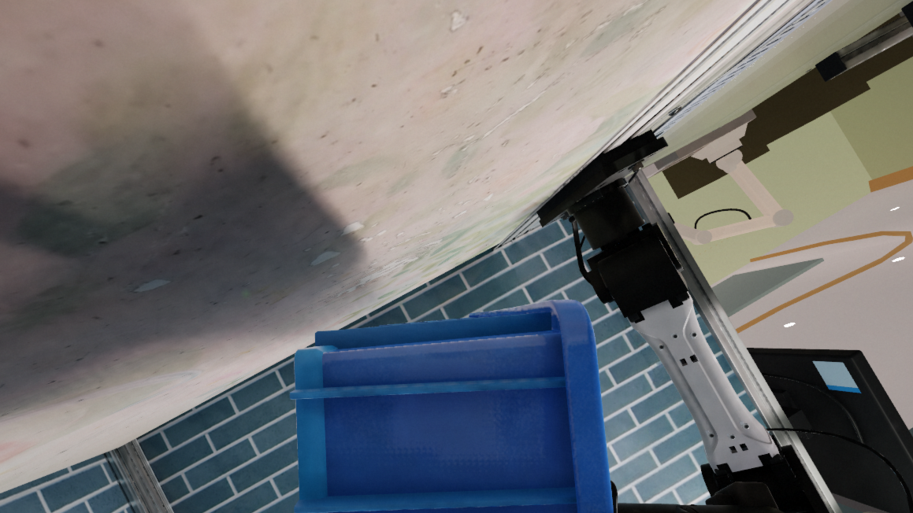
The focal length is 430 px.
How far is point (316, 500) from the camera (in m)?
0.088
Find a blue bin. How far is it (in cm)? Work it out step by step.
Location: (471, 411)
Edge pixels: (295, 504), (611, 488)
Span in the image = sqrt((611 - 295)^2 + (504 - 488)^2) = 316 px
True span ≈ 6.0 cm
Distance from the camera = focal length * true span / span in the image = 430 * 6.0 / 316 = 8.2 cm
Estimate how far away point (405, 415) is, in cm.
9.0
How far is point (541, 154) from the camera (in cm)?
28.6
